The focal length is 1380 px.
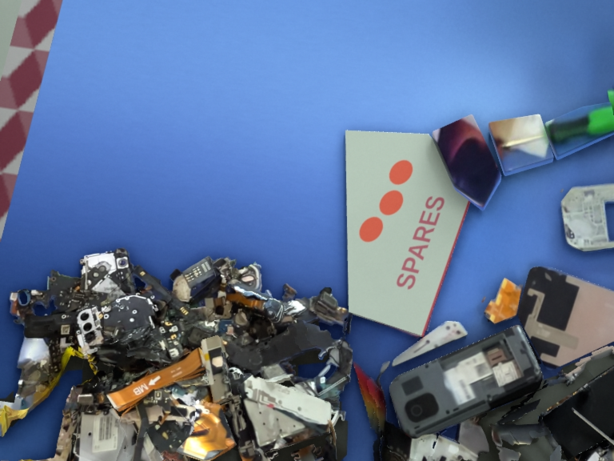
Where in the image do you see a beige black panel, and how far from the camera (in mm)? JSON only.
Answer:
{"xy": [567, 324], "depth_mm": 1083}

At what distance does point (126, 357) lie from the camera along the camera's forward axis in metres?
1.073

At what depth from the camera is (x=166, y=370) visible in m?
1.053

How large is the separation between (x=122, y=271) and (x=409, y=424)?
0.865 ft

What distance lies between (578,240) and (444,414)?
178 mm

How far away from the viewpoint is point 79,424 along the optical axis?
3.460 feet

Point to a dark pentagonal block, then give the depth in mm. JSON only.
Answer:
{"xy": [474, 166], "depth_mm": 1108}

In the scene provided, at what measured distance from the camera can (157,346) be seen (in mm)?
1083

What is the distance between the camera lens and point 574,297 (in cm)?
108.9

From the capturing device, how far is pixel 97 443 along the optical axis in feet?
3.425

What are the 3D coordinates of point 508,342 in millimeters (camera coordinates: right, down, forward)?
(157, 87, 1072)

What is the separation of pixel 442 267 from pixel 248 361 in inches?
6.77

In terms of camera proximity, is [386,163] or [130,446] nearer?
[130,446]

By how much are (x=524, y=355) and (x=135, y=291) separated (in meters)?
0.314

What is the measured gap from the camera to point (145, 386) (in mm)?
1047

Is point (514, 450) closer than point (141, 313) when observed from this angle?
Yes

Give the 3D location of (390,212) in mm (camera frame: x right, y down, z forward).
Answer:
(68, -15, 1119)

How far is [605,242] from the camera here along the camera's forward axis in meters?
1.095

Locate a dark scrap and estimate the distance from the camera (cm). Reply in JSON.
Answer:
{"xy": [519, 426], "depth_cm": 103.3}
